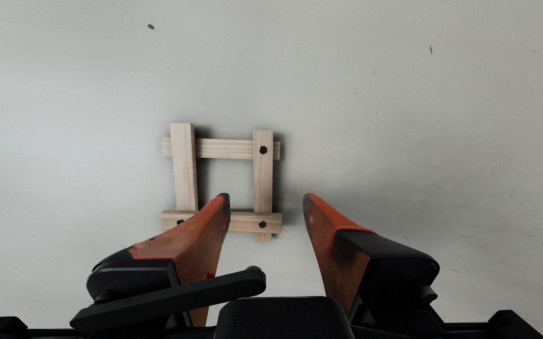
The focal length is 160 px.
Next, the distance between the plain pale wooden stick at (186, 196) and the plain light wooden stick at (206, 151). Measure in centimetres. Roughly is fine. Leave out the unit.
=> 5
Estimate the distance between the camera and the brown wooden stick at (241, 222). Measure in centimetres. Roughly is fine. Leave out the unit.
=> 15
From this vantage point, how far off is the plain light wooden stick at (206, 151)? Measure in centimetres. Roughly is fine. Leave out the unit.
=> 15
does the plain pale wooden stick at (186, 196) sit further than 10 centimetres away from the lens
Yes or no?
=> yes
